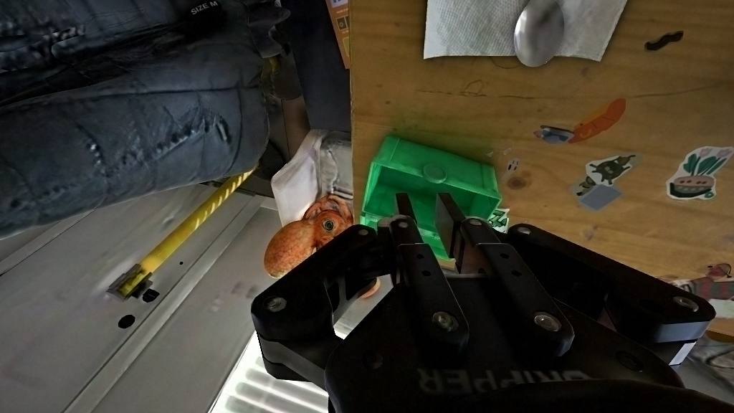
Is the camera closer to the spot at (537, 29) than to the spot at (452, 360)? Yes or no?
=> no
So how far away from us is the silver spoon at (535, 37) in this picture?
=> Approximately 227 mm.
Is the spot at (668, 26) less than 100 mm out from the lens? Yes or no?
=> no
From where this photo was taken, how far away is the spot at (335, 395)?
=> Somewhere near 61 mm.
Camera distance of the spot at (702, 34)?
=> Estimated at 204 mm.
